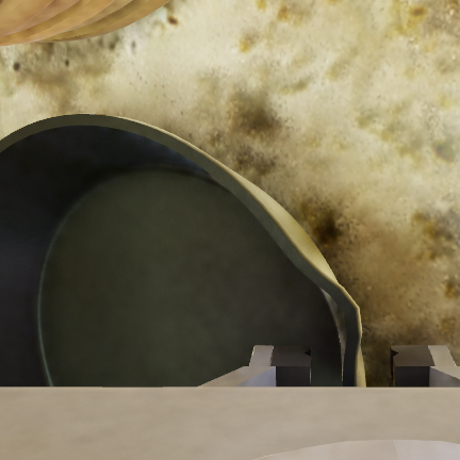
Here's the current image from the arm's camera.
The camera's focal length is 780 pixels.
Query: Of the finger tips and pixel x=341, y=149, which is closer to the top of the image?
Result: Pixel x=341, y=149
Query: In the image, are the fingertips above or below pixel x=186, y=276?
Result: Below
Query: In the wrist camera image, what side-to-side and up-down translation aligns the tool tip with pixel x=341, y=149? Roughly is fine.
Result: 0 centimetres to the left and 6 centimetres up
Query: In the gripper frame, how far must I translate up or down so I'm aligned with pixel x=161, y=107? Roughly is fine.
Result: 7 centimetres up
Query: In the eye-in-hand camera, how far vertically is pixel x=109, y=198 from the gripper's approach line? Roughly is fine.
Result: 4 centimetres up
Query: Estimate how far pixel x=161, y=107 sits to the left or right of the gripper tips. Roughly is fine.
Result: 6 centimetres to the left
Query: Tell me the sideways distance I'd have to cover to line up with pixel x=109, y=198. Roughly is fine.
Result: 7 centimetres to the left
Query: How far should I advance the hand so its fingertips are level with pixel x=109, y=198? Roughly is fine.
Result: About 5 centimetres
